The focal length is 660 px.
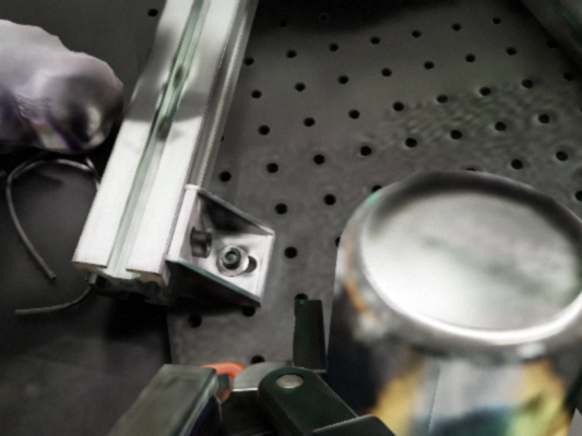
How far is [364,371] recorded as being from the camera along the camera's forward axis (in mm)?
126

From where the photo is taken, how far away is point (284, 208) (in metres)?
0.341

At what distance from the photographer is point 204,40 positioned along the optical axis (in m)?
0.341

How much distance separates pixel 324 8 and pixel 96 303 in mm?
221

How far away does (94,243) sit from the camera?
0.938 ft

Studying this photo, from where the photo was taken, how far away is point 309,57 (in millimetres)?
386

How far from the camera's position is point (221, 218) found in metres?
0.316

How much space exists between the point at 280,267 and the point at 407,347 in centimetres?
21.0

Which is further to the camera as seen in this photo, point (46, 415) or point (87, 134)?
point (87, 134)

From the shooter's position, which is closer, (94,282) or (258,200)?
(94,282)

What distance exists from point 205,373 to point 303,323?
3.6 cm

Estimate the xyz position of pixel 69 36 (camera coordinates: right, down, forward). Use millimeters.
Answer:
(-138, -113, 416)

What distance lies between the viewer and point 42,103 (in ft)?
1.106

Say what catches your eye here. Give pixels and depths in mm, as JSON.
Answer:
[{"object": "white bag", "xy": [64, 106], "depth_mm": 340}]

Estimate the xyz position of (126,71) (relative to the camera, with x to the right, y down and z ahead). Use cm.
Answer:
(-9.9, -8.9, 40.1)

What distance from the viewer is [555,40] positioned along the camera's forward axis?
1.269 ft

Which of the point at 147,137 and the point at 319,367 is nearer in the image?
the point at 319,367

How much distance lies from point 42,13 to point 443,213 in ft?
1.225
